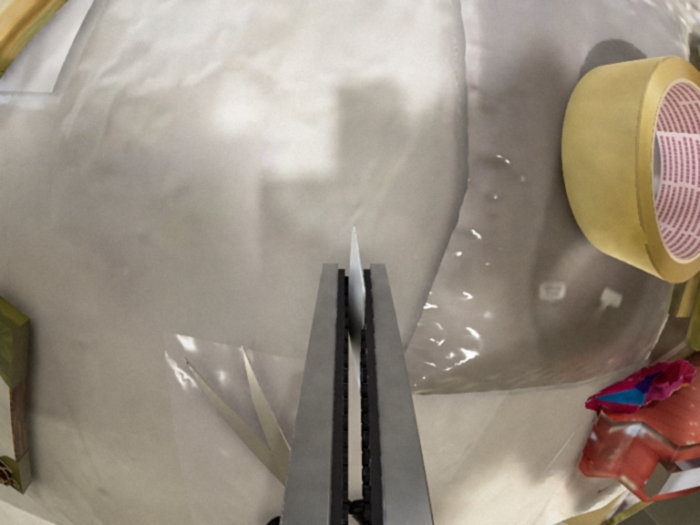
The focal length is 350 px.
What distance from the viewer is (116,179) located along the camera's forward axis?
13.0 cm

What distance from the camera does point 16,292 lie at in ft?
0.437

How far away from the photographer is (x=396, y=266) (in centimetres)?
15.7

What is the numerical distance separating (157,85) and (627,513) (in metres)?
1.288

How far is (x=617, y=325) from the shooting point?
0.543 feet

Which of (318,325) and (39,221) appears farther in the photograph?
(39,221)

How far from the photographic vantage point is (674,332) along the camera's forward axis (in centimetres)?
20.8

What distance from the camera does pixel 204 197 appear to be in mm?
138

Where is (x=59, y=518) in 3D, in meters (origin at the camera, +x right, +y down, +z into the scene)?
(-0.262, 0.231, 0.181)

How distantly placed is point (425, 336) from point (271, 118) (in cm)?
11.8

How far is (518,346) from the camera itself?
6.16 inches

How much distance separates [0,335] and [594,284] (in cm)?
31.6

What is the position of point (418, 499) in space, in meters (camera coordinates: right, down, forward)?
(0.012, 0.042, 0.052)

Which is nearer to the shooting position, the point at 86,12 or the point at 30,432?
the point at 86,12

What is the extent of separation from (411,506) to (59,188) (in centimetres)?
18.3

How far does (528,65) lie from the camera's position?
125 millimetres

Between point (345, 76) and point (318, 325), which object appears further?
point (345, 76)
